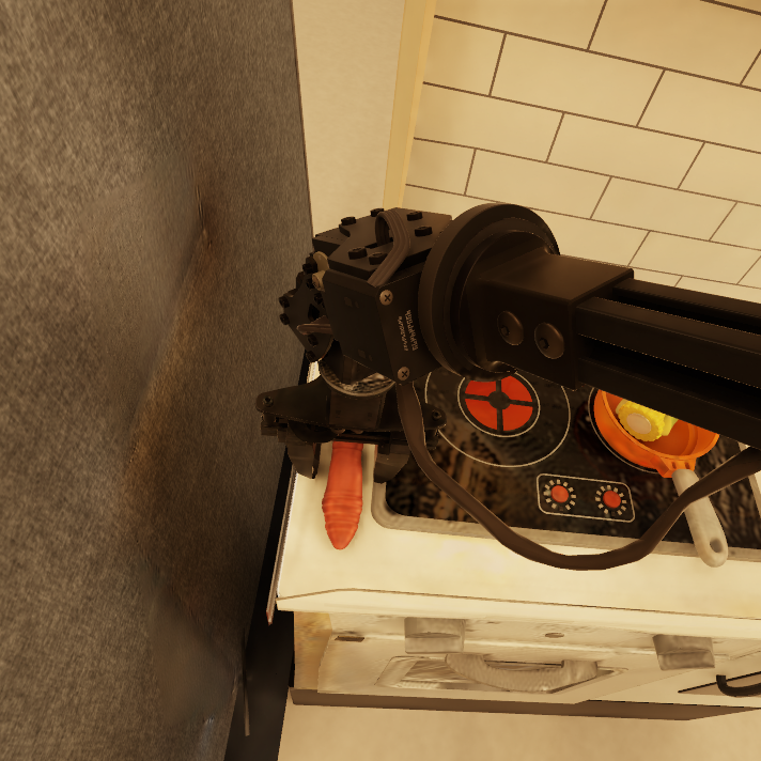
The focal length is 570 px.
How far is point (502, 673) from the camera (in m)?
0.460
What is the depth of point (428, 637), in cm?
37.7
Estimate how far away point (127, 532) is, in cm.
45.4
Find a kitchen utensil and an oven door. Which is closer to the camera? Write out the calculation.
Kitchen utensil: pixel (341, 517), depth ≈ 33.3 cm
Oven door: pixel (363, 652), depth ≈ 46.5 cm
Compare the depths: 33.3 < 46.5
Closer: kitchen utensil
